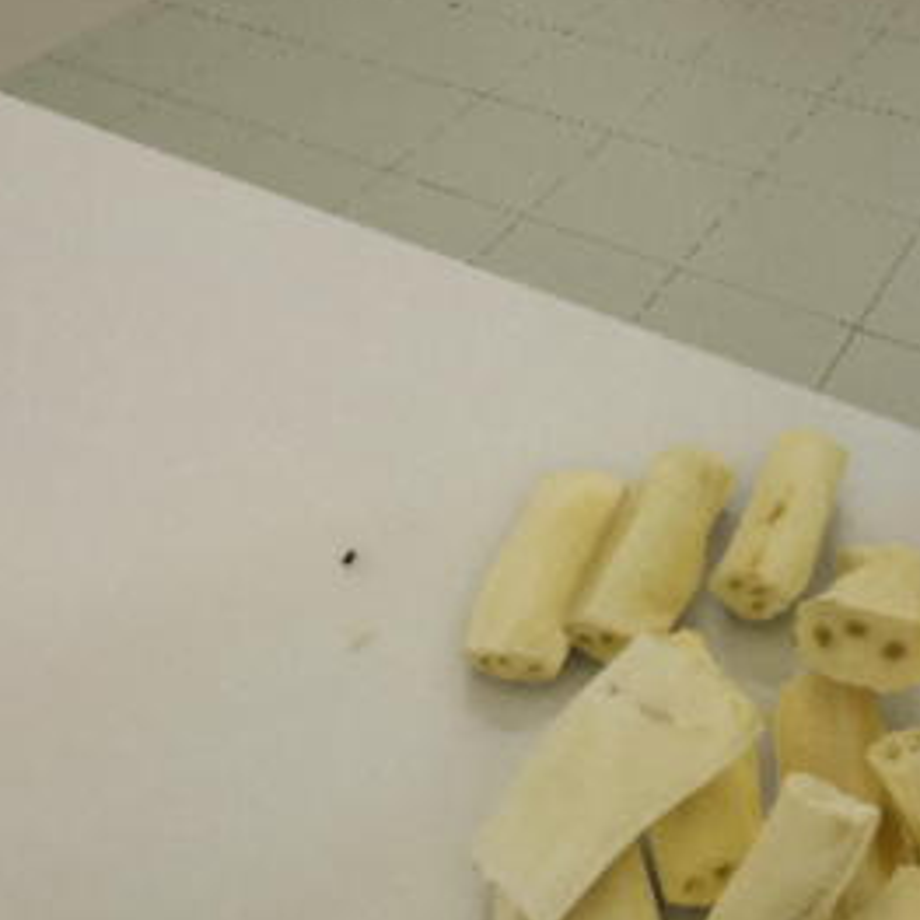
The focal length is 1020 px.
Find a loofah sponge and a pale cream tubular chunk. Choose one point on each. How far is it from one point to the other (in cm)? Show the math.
Loofah sponge: at (554, 795), depth ≈ 48.5 cm
Pale cream tubular chunk: at (788, 876), depth ≈ 44.0 cm
Gap across the image ≈ 10.5 cm
Depth gap = 48.5 - 44.0 = 4.5 cm
Straight-line distance = √(gap across the image² + depth gap²) = √(10.5² + 4.5²) = 11.4 cm
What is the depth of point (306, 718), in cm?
62.5
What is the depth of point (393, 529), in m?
0.724
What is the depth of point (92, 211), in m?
1.014
